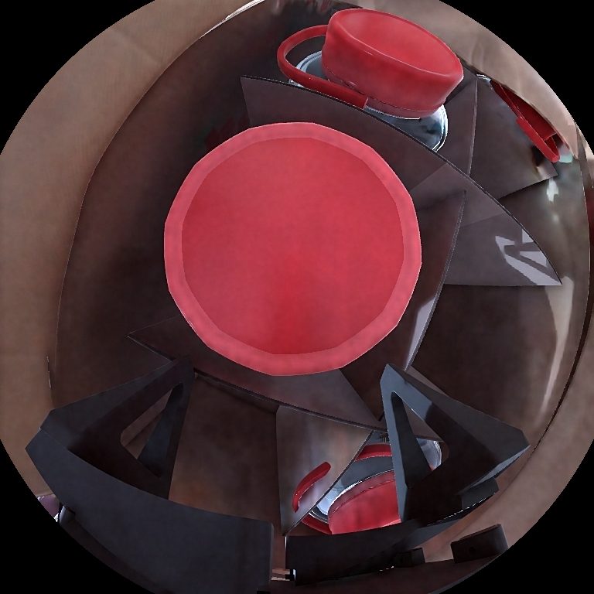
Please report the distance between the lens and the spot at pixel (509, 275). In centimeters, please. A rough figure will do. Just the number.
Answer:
18
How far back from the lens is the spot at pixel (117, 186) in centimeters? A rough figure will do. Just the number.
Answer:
8
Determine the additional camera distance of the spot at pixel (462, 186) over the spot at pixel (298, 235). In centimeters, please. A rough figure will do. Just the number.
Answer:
3
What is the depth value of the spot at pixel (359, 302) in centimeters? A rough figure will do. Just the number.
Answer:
8
